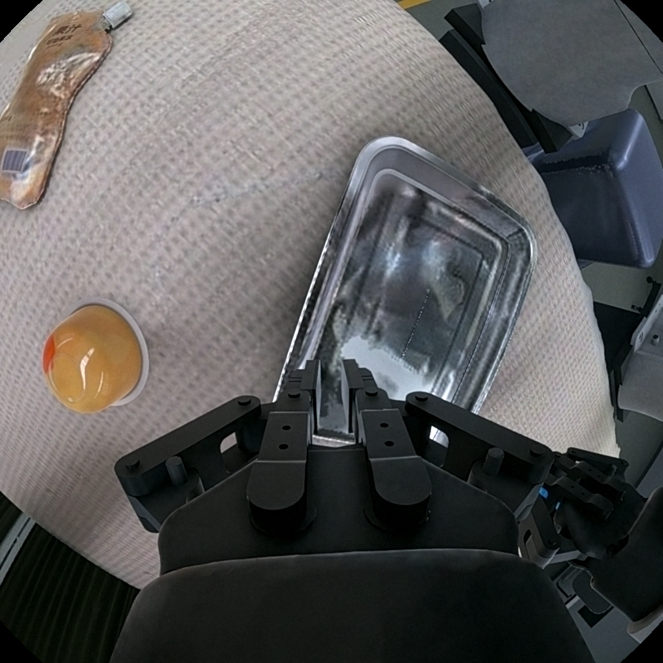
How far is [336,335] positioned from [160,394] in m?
0.14

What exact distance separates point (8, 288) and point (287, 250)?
0.25 metres

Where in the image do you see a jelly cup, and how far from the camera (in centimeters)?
(94, 353), 14.6 centimeters

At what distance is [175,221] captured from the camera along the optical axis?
175 millimetres

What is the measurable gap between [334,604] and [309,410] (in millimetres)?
83

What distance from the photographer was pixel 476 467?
0.08 m

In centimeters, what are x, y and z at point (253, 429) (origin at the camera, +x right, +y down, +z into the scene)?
(-2.8, 3.6, 10.4)

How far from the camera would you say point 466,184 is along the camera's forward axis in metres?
0.19

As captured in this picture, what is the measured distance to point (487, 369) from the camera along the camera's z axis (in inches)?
9.35

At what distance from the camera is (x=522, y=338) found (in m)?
0.26

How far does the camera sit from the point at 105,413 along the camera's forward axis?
0.646ft

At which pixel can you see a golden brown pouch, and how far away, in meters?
[24, 185], 0.125 meters

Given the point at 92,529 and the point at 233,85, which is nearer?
the point at 233,85

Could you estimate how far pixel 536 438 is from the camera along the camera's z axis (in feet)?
1.01

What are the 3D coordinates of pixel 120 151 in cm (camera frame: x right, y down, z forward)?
(-15.0, -12.8, 15.2)

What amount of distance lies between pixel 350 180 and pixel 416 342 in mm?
131

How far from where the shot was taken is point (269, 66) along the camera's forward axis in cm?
15.6

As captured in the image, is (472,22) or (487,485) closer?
(487,485)

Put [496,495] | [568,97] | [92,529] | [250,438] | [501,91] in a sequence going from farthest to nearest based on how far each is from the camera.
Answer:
[92,529] > [501,91] > [568,97] > [250,438] > [496,495]
